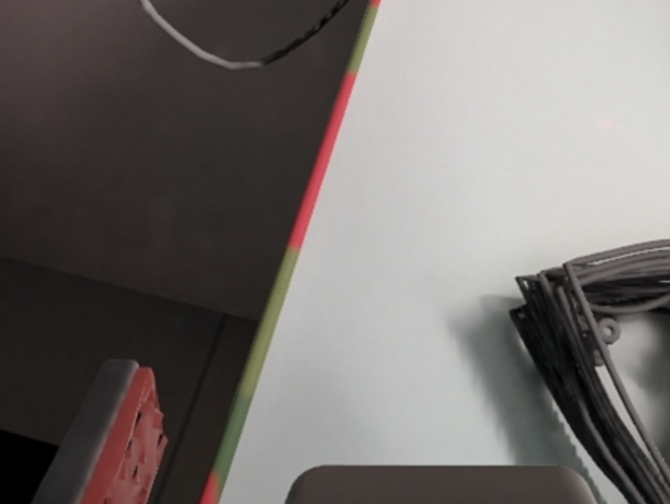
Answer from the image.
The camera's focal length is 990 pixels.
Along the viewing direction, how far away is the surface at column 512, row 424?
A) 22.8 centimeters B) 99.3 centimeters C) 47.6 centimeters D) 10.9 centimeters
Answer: A)
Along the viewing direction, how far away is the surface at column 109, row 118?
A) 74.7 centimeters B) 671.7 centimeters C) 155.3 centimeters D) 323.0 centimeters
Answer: A)
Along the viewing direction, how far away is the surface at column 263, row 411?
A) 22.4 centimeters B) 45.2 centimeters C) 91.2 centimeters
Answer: A)
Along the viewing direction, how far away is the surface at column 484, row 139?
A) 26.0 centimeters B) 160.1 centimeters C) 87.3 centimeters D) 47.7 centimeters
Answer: A)
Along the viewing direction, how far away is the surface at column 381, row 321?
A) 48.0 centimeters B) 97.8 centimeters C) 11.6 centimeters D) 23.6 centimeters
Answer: D)
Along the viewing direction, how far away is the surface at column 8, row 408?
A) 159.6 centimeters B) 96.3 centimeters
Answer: B)
